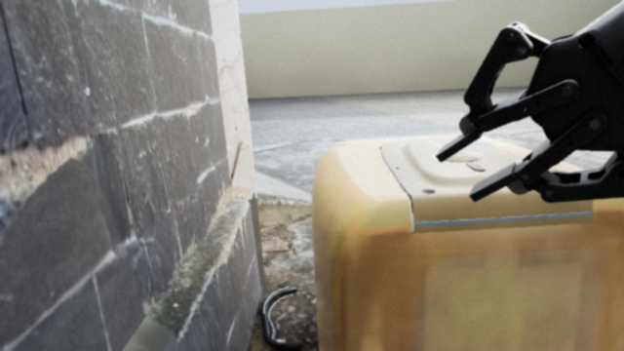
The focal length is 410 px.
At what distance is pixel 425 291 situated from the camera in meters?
0.418

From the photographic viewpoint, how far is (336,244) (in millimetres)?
415

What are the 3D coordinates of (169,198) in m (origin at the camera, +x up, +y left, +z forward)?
(-0.028, 0.176, 0.510)

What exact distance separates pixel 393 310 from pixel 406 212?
10.4 centimetres

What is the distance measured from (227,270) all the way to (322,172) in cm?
21.3

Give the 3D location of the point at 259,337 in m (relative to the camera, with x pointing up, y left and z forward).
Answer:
(-0.299, 0.096, 0.762)

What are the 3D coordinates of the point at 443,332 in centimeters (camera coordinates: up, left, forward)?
(-16.4, -13.7, 43.0)

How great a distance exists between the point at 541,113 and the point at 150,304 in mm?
405

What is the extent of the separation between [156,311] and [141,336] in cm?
4.2

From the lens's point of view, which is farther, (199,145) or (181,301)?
(199,145)

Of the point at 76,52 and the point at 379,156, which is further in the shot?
the point at 379,156

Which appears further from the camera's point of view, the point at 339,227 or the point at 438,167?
the point at 438,167

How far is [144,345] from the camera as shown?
391 mm

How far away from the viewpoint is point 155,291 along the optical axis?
45.3 cm

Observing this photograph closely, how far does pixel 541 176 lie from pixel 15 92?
0.357 m

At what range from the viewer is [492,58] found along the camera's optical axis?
273 millimetres

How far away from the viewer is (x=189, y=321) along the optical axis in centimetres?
46.1

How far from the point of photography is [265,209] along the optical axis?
134.0 centimetres

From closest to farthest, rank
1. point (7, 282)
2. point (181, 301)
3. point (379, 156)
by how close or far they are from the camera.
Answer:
point (7, 282) → point (181, 301) → point (379, 156)

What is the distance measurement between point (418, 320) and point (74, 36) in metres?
0.408

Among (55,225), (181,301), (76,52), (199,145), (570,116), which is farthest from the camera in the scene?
(199,145)

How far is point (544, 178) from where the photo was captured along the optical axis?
293mm

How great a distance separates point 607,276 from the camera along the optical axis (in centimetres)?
42.3
